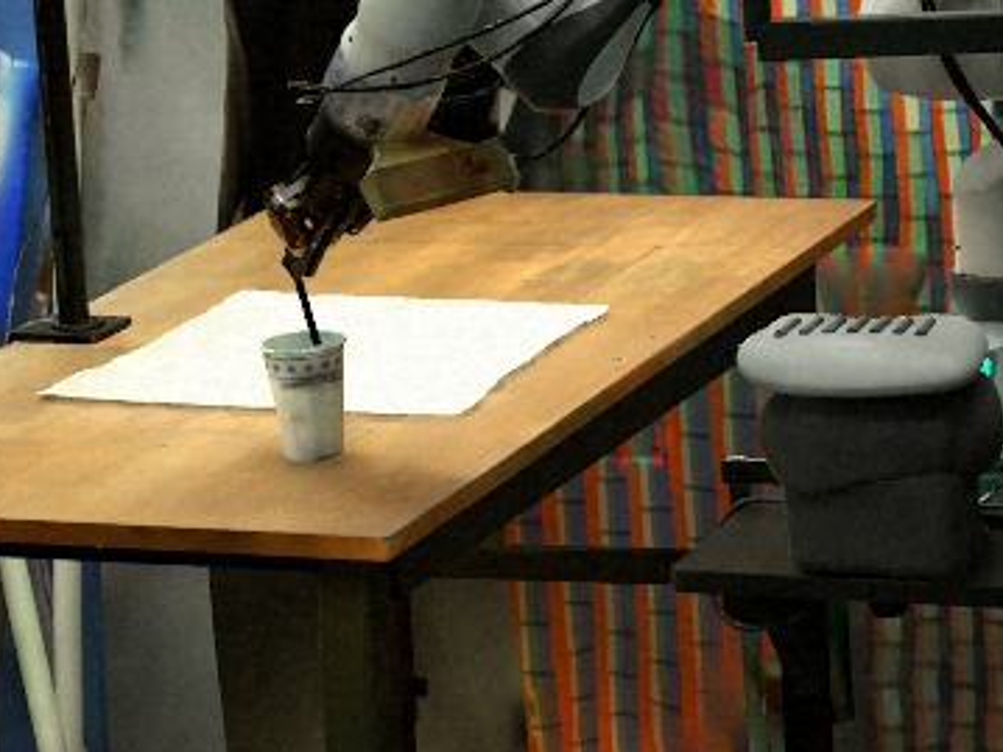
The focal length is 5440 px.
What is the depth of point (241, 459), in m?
4.387
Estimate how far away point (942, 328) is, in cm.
422.2
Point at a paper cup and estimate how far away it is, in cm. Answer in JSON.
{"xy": [294, 367], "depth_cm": 433.9}
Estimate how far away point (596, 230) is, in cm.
514.6
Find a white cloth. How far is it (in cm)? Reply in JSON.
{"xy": [440, 348], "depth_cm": 471.3}
